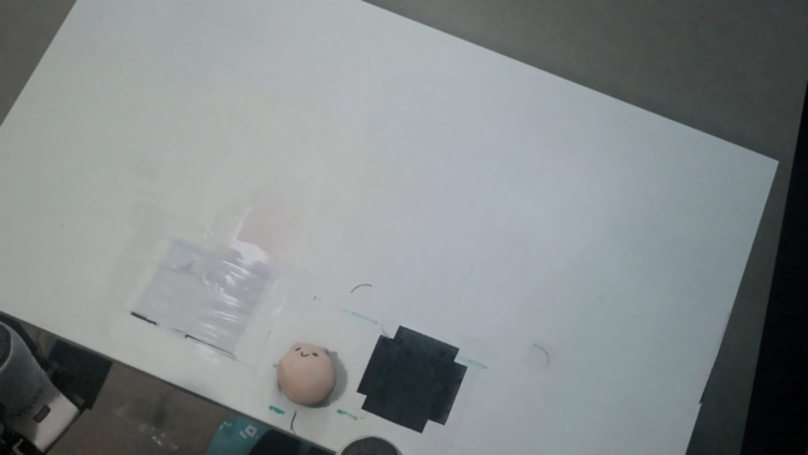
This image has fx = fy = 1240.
Quick one: is the round toy at <305, 375> under 0.05 m wide?
1) Yes
2) No
Answer: 2) No
